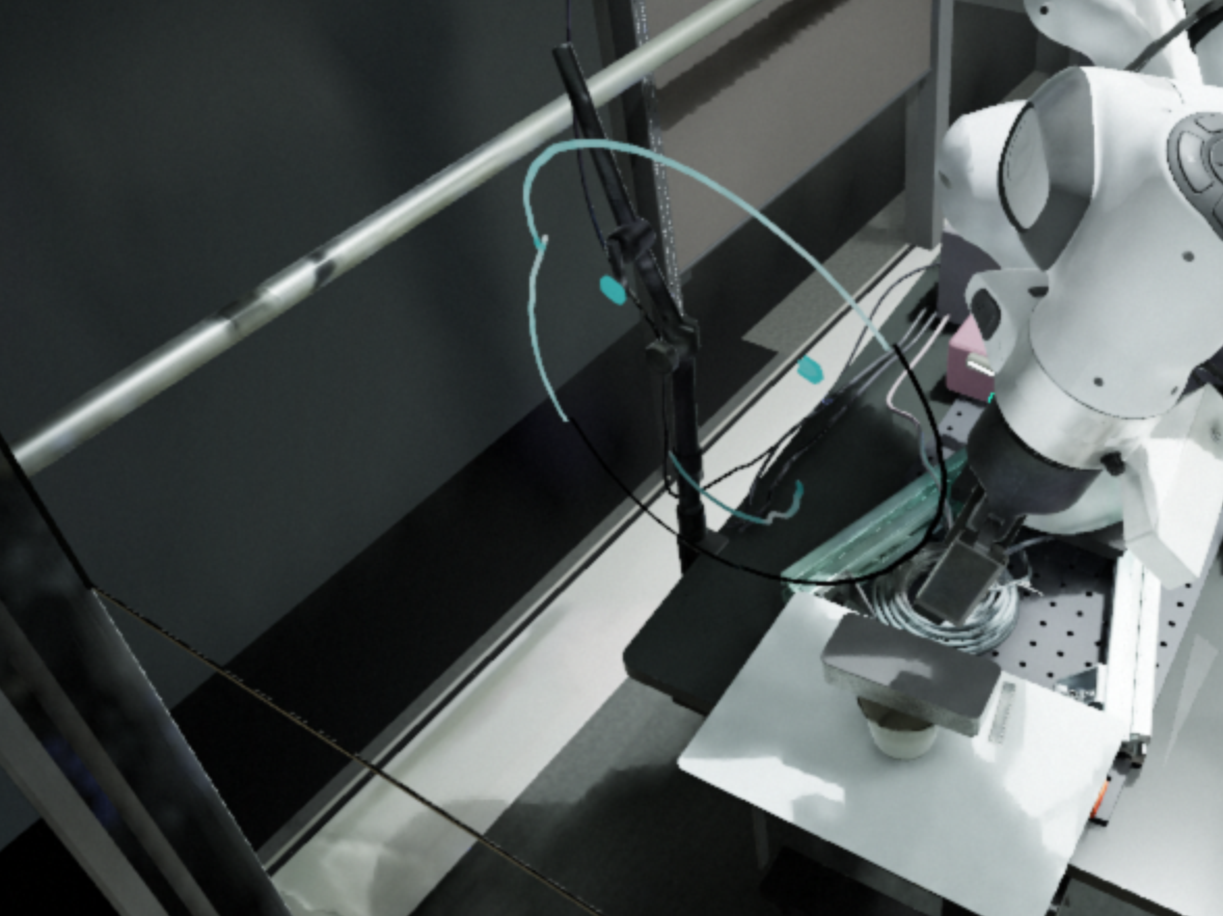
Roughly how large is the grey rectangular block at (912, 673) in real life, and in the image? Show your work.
True size: about 13.2 cm
Endpoints: (826, 641), (992, 703)
Size in pixels = sqrt((992 - 826)^2 + (703 - 641)^2) = 177 px
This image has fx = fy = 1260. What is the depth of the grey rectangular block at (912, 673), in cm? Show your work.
Distance from the camera = focal length * true size / size in pixels = 1260 * 13.2 / 177 = 94.0 cm
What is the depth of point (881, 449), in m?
1.322
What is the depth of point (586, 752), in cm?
196.1
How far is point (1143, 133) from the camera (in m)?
0.590
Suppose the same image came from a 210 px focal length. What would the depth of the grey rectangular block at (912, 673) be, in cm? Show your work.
Distance from the camera = focal length * true size / size in pixels = 210 * 13.2 / 177 = 15.7 cm
